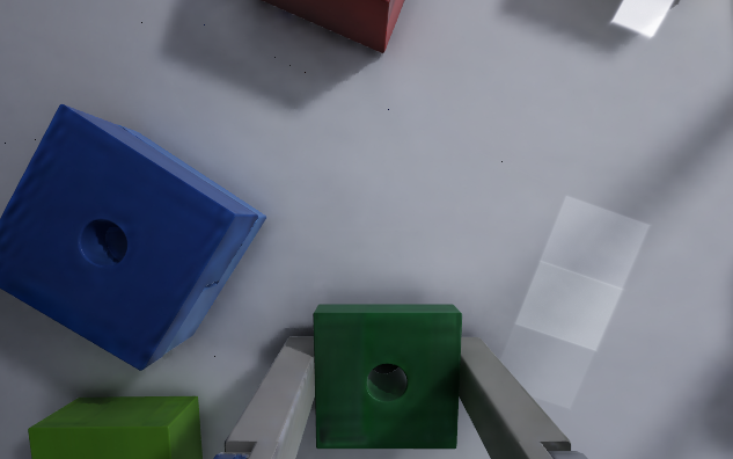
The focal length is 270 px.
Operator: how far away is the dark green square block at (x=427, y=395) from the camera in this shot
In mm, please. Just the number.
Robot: 106
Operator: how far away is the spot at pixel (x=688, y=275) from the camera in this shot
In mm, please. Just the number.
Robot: 125
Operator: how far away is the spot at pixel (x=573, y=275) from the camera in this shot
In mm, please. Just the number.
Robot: 125
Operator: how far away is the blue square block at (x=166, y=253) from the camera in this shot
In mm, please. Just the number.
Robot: 96
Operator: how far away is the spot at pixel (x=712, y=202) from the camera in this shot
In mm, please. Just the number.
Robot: 124
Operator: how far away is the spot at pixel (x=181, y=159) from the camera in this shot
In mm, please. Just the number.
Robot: 126
